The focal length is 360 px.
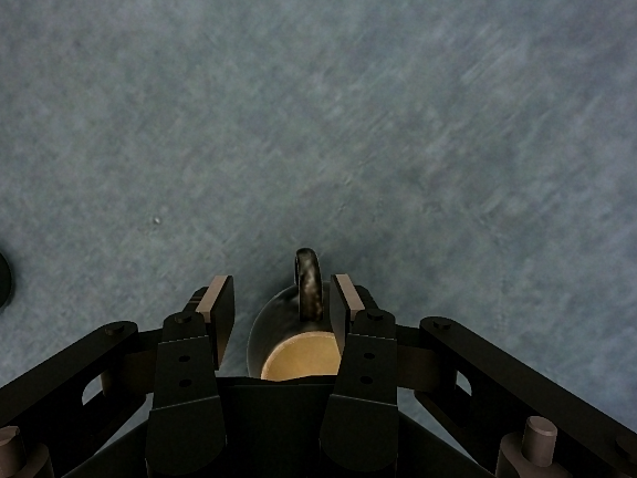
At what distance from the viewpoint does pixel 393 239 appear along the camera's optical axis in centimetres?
24.5

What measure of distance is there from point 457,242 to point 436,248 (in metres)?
0.014

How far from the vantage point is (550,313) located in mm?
251

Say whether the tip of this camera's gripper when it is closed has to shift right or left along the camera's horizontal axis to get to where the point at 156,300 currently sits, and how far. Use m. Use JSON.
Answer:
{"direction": "left", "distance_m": 0.101}

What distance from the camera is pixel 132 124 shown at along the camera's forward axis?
0.236 metres

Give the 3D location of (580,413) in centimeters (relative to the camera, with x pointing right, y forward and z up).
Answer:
(5.1, 7.4, -3.4)

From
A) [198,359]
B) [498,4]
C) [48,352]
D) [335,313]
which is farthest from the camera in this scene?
[48,352]

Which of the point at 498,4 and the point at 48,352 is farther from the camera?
the point at 48,352

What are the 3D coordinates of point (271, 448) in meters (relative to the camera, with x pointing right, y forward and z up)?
(-0.009, 0.064, -0.037)

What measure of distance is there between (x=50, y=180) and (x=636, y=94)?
15.23 inches

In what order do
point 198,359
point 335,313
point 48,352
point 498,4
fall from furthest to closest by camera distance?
1. point 48,352
2. point 498,4
3. point 335,313
4. point 198,359

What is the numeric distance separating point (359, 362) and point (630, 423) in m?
0.287

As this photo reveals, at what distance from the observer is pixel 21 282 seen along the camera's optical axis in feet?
0.810

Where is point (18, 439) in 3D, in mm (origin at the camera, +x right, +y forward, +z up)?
(-56, 63, -37)

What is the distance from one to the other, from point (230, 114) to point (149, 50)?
6.8 cm

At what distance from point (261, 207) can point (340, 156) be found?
0.205ft

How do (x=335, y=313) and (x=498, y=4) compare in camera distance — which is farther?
(x=498, y=4)

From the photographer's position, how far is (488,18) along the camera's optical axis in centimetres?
23.0

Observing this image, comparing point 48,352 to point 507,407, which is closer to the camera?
point 507,407

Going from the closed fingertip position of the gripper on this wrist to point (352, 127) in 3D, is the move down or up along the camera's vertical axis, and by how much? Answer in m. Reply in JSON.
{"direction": "up", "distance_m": 0.099}

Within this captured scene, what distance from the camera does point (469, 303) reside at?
250mm

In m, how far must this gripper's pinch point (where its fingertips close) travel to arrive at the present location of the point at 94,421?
0.077

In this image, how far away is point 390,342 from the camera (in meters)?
0.088

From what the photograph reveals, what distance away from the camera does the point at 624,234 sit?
0.245 m

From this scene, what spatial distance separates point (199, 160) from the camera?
0.238 metres

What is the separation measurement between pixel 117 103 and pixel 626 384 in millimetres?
391

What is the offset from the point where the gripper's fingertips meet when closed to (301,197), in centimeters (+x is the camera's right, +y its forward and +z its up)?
(0.4, 9.1, 5.4)
